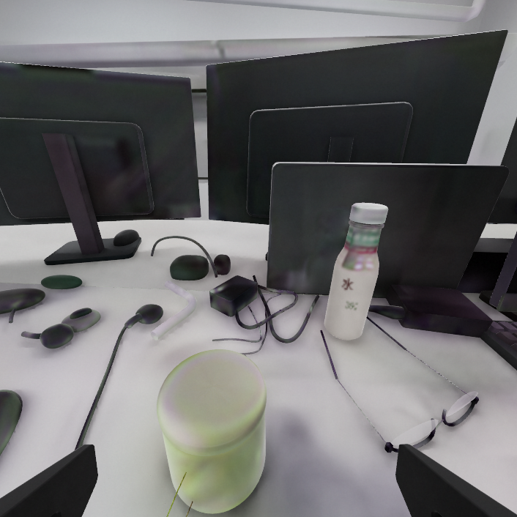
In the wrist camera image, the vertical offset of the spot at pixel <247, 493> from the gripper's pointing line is 0.130 m down.
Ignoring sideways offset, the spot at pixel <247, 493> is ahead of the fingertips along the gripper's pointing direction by 0.084 m.
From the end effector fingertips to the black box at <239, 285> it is 0.352 m.
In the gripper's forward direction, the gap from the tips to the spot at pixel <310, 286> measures 0.374 m.
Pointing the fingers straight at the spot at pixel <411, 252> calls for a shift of 0.287 m to the right and 0.032 m up.
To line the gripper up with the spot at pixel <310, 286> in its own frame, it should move 0.122 m to the right and 0.039 m down.
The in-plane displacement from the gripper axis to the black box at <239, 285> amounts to 0.016 m to the left and 0.031 m down.
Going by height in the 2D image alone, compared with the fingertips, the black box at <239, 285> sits higher.
